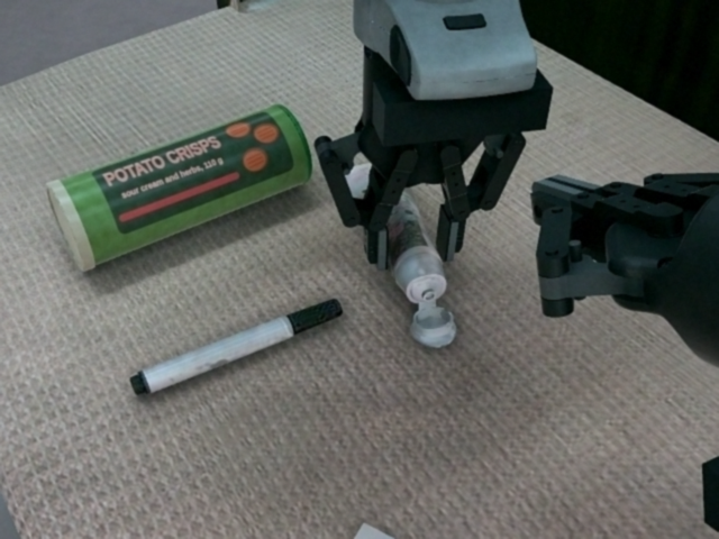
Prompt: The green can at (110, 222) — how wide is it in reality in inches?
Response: 2.5 inches.

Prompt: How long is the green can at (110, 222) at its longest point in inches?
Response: 6.9 inches.

